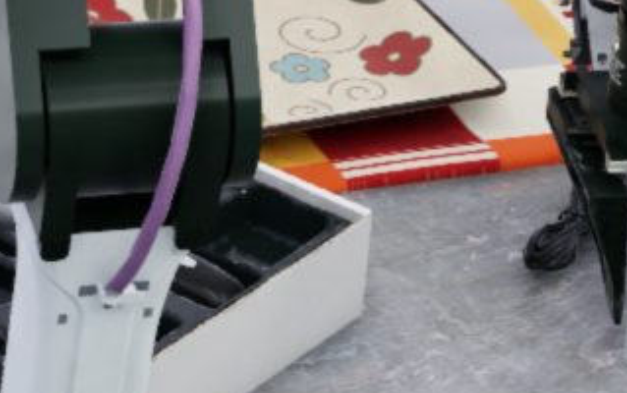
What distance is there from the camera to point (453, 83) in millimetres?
2113

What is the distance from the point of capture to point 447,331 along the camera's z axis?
191.9cm

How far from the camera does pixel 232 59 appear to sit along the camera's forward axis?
4.340ft

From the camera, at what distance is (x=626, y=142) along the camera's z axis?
1840mm

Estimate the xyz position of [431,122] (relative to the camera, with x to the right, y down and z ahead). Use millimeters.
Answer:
(67, -42, 2104)

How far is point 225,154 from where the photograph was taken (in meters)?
1.329

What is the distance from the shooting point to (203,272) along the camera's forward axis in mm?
1842

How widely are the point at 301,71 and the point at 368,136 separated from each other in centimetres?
7.0

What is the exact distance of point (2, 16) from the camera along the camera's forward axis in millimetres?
1307

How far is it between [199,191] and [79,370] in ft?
0.322

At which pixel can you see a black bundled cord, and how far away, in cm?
[557,238], 197.5 cm

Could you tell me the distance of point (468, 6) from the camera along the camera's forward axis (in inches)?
87.89

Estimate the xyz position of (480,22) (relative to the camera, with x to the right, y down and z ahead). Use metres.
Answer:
(0.100, -0.104, 2.216)

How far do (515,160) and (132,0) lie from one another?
260 millimetres
